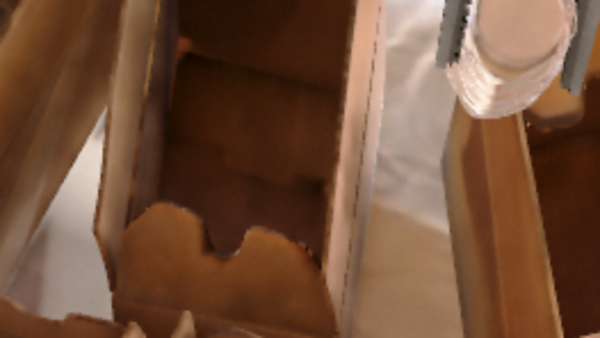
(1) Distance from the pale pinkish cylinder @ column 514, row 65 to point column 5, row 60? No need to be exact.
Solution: ~1 foot
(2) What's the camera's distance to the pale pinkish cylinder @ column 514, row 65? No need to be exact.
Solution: ~3 feet
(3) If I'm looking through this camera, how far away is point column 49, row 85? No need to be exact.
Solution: ~4 feet
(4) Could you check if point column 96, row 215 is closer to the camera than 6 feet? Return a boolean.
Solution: true
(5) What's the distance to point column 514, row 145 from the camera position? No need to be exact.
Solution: ~4 feet
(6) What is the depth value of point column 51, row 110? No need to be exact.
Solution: ~4 feet
